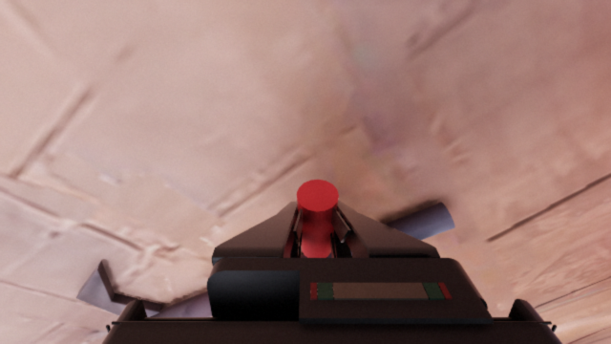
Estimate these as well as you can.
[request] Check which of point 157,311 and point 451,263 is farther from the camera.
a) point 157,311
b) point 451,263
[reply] a) point 157,311
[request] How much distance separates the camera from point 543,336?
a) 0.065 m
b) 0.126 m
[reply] a) 0.065 m
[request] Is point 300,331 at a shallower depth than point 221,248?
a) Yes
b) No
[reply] a) Yes
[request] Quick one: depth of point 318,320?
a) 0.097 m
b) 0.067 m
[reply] b) 0.067 m
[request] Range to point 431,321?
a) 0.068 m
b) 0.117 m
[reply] a) 0.068 m
